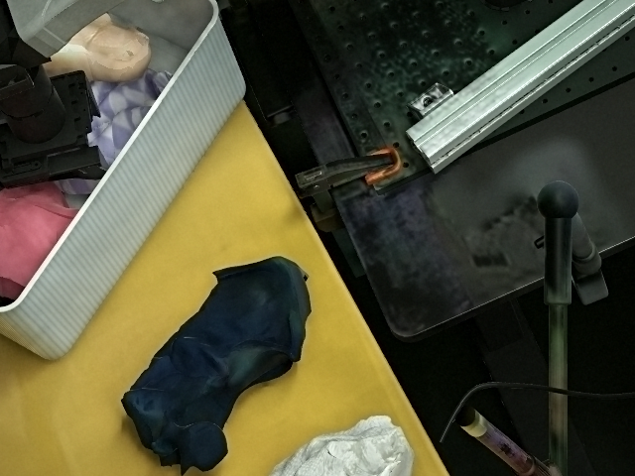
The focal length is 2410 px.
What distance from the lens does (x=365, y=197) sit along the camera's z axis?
2.42 m

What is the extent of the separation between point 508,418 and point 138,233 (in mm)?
819

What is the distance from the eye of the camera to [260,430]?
235.3cm

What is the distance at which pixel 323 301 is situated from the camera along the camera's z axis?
2394 millimetres

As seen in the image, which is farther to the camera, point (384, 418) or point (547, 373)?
point (547, 373)

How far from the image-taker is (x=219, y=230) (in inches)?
96.61

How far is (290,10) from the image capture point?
8.287ft

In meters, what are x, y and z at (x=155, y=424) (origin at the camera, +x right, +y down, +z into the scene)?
(-0.156, 0.179, 2.313)

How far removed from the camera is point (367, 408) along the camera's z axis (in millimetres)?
2337

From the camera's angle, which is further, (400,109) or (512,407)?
(512,407)

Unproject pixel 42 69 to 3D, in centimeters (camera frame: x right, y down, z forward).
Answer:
(-26.3, -16.1, 230.7)

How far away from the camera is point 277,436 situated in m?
2.35

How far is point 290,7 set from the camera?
99.50 inches

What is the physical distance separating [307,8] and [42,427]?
1.683 ft

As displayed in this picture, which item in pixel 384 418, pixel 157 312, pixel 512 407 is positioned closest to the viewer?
pixel 384 418

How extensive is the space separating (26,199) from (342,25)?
1.240ft

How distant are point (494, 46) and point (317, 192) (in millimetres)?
236
